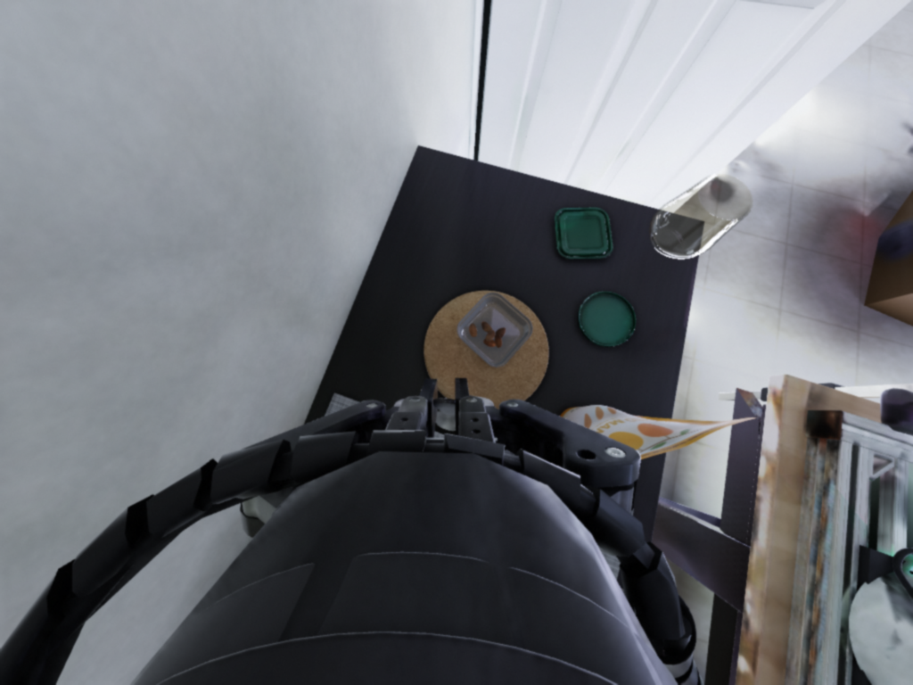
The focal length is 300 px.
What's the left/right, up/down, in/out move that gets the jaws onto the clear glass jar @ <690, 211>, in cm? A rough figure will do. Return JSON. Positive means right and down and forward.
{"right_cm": 31, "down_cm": -16, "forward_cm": 24}
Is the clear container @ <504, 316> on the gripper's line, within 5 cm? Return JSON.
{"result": false}
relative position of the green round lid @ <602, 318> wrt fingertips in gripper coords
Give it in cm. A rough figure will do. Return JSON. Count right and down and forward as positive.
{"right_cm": 23, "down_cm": -2, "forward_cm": 28}
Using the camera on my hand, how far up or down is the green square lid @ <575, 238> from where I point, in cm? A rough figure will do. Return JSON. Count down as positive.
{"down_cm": -14}
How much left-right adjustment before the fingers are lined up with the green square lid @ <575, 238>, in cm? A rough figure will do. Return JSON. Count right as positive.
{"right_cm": 20}
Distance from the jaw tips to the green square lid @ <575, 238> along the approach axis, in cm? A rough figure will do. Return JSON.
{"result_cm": 33}
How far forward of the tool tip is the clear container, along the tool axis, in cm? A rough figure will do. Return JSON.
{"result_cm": 27}
